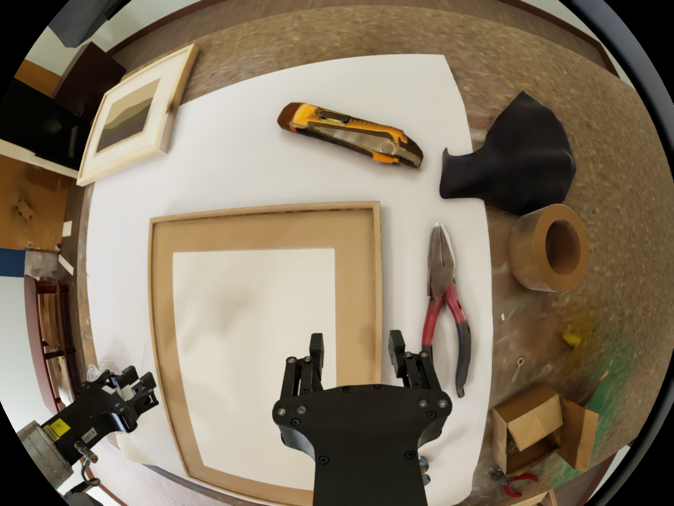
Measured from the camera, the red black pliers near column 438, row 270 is 8.6 inches away.
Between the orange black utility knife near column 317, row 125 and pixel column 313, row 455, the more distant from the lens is the orange black utility knife near column 317, row 125.
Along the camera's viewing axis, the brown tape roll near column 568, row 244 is 7.4 inches out.
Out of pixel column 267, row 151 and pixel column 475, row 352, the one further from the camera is pixel column 267, row 151.
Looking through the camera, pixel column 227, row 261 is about 9.5 inches away.
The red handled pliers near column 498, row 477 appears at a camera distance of 7.6 inches.
